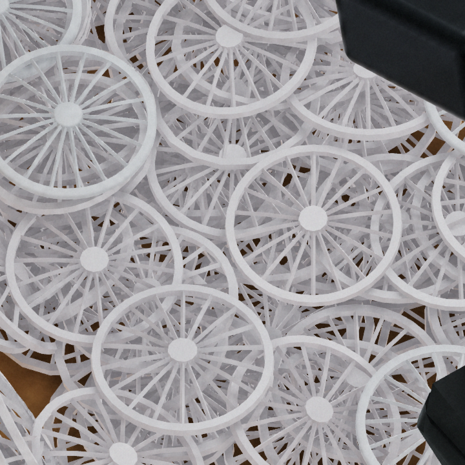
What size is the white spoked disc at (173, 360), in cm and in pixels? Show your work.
Actual size ≈ 5.2 cm
Endpoints: (91, 360), (273, 360)
Apparent size = 273 - 91 = 182 px
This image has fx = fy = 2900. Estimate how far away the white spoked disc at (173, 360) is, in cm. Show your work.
Distance = focal length × actual size / apparent size = 2900 × 5.2 / 182 = 82.9 cm
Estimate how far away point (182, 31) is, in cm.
88.4
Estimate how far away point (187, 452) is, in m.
0.815
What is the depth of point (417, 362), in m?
0.854
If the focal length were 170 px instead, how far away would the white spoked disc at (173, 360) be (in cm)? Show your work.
Distance = focal length × actual size / apparent size = 170 × 5.2 / 182 = 4.9 cm
